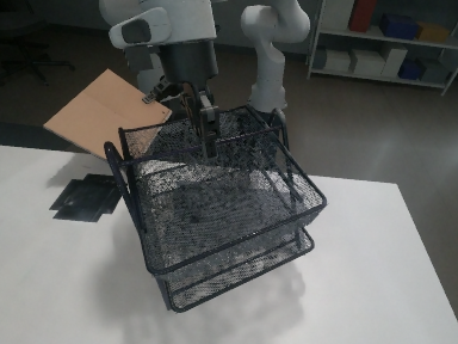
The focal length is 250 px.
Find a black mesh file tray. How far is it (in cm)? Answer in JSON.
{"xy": [137, 197], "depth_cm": 36.2}
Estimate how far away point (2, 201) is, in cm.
60.4
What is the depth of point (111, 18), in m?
0.88
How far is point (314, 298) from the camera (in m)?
0.51
